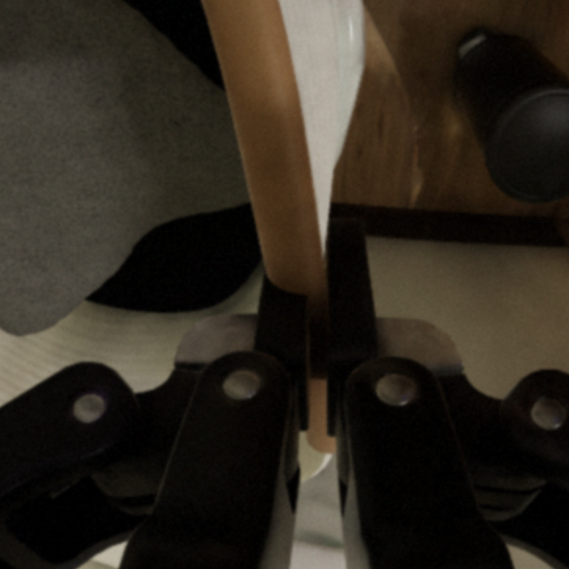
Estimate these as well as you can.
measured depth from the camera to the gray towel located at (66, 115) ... 6.4 in
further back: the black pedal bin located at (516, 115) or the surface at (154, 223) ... The black pedal bin located at (516, 115)
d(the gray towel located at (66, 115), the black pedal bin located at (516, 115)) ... 22.8 in
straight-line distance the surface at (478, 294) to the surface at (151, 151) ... 30.0 in
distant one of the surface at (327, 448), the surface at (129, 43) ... The surface at (129, 43)
